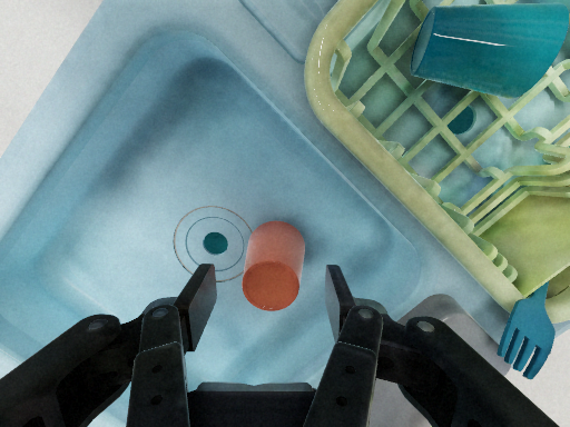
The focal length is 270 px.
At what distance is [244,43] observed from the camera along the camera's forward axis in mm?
108

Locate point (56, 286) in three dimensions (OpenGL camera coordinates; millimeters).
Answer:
(-165, -53, -194)

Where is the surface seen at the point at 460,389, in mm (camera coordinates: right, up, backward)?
(46, -46, -70)

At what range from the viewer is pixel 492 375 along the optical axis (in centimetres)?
6.9

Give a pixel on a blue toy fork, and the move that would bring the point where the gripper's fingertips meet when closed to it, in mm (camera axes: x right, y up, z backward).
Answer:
(538, 323), offset (126, -18, 19)

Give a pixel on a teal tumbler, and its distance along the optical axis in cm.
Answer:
(488, 46), 12.2 cm

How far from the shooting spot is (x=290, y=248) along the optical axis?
156 millimetres

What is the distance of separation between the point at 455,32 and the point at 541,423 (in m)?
0.146

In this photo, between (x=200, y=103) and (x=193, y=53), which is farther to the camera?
(x=200, y=103)

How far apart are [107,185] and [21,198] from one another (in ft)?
0.178

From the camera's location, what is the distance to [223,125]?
17.0 cm

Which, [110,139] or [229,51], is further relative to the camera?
[110,139]

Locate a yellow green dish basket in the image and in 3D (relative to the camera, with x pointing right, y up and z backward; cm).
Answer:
(512, 256), at (12.3, -2.3, -14.5)

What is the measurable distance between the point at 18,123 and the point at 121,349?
23.0 centimetres

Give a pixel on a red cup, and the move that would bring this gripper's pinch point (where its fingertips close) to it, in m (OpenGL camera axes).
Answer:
(267, 259), offset (-0.001, 0.009, 0.005)

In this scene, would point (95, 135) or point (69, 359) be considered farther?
point (95, 135)

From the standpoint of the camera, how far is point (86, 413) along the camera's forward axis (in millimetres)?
83

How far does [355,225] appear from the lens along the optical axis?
18.7 cm

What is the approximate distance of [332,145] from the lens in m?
0.118

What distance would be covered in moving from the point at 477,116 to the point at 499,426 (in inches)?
6.78

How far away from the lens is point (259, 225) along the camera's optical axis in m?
0.190
